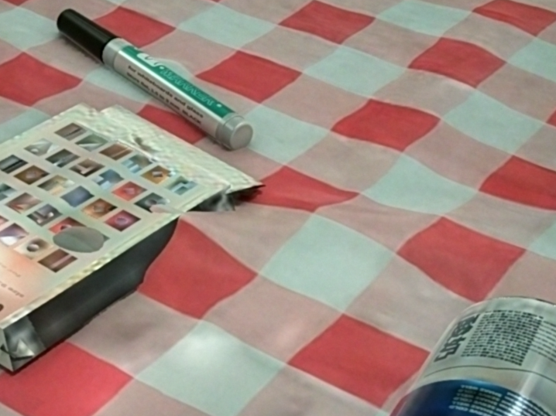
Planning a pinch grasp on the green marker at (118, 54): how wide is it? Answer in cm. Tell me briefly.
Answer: 1.6 cm
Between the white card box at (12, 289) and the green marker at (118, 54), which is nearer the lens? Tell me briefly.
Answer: The nearer one is the white card box.
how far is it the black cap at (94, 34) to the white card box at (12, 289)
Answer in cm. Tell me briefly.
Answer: Around 21.3 cm.
